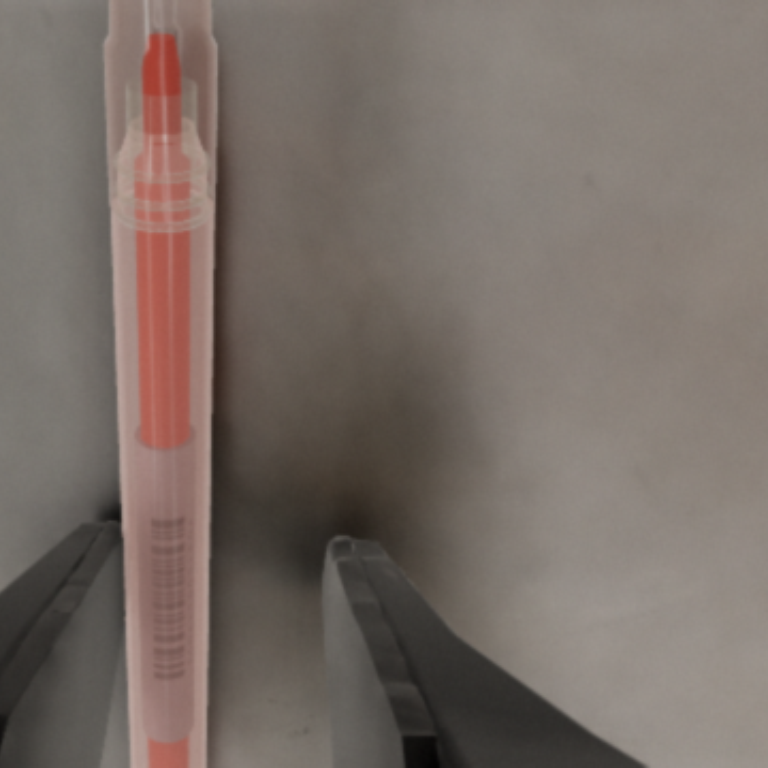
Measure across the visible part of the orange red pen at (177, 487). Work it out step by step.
Physical span ≈ 1.0 cm
Edges: (121, 487), (210, 487)
Apparent span = 210 - 121 = 89 px
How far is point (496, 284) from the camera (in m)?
0.132
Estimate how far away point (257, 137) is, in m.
0.123
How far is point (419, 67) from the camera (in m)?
0.119
